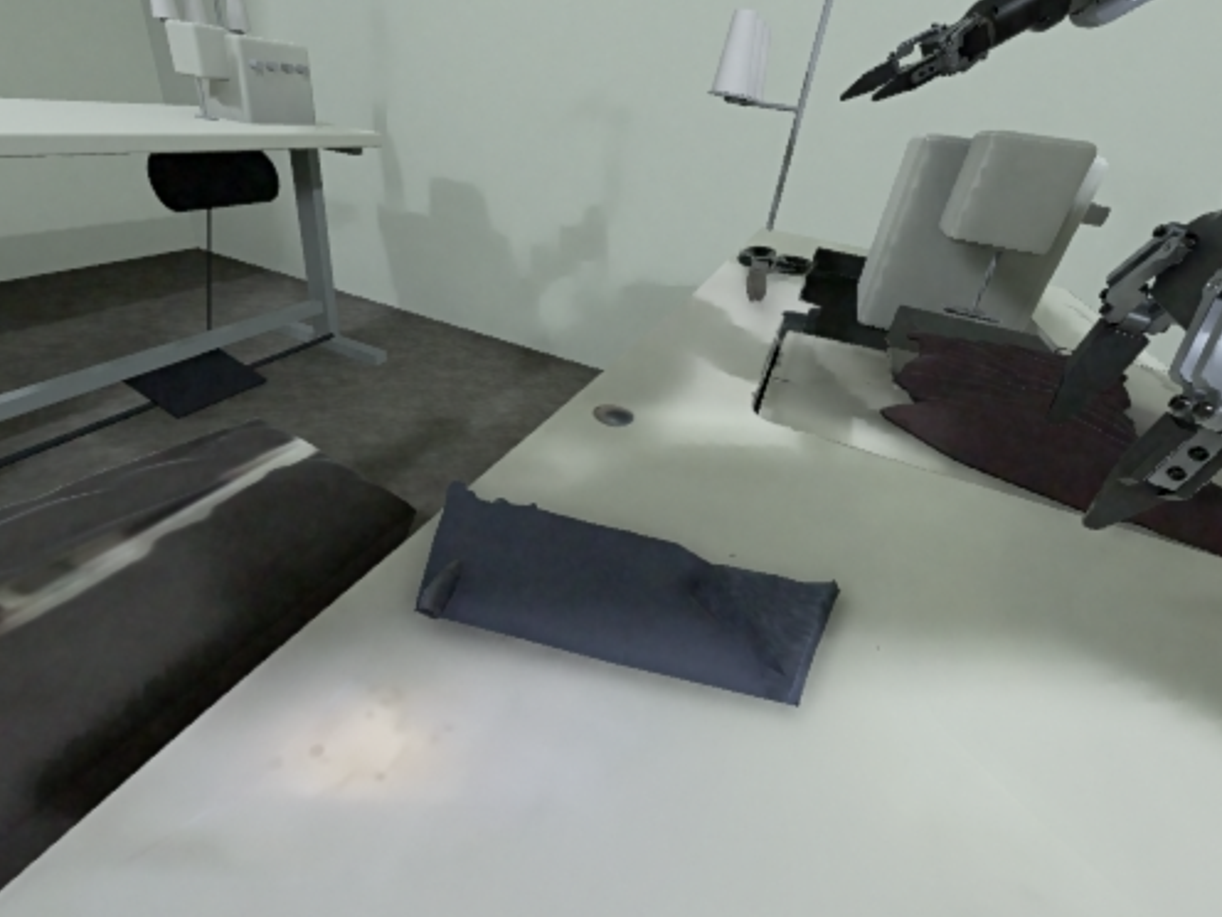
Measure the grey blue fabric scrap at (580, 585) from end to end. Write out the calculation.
Real span ≈ 15.4 cm
Endpoints: (431, 546), (817, 647)
Span in pixels = √((817 − 431)² + (647 − 546)²) = 399 px
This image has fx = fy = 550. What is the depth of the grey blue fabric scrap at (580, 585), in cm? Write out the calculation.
Distance from the camera = focal length × real span ÷ span in pixels = 550 × 15.4 ÷ 399 = 21.2 cm
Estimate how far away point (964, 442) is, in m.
0.38
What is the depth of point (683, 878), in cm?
14.6
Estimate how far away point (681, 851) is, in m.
0.15
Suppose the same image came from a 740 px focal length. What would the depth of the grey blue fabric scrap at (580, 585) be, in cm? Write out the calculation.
Distance from the camera = focal length × real span ÷ span in pixels = 740 × 15.4 ÷ 399 = 28.6 cm
